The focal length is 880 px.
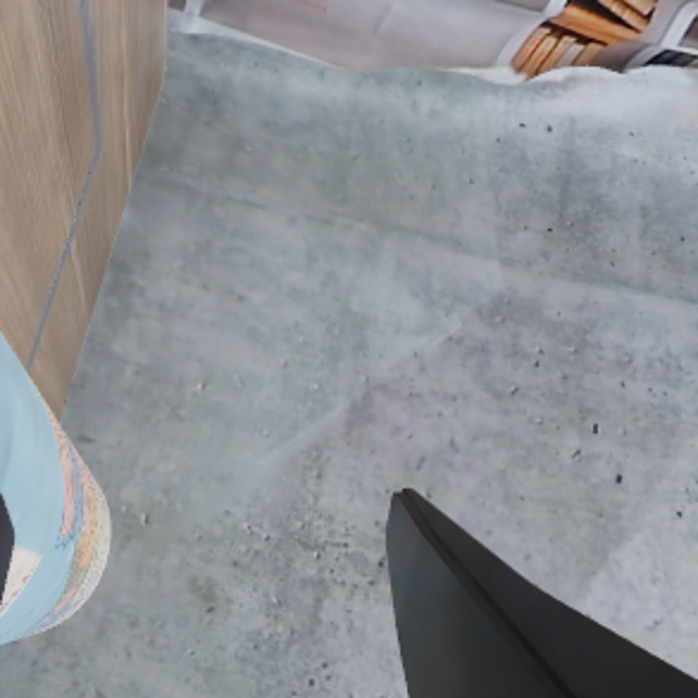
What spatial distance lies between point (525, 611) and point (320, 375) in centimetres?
88.4

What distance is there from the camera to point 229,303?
965 millimetres

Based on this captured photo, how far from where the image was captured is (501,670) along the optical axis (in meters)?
0.074

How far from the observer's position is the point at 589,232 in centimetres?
108.3

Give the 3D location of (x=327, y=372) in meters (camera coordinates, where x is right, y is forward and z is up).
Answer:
(-0.027, 0.963, -0.024)

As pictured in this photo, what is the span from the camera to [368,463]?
3.088 feet

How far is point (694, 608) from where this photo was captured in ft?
3.161

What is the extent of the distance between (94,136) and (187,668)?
0.502 metres

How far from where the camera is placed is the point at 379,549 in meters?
0.916

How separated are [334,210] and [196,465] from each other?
33.8cm

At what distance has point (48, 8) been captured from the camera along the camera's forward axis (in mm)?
484

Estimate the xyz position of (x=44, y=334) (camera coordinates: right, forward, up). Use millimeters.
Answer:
(-251, 695, 12)

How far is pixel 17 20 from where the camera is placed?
434 millimetres

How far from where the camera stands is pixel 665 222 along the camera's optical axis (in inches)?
43.61

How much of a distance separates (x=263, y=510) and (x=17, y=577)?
0.638 metres

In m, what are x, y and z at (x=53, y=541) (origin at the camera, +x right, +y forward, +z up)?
(-0.107, 0.311, -0.069)
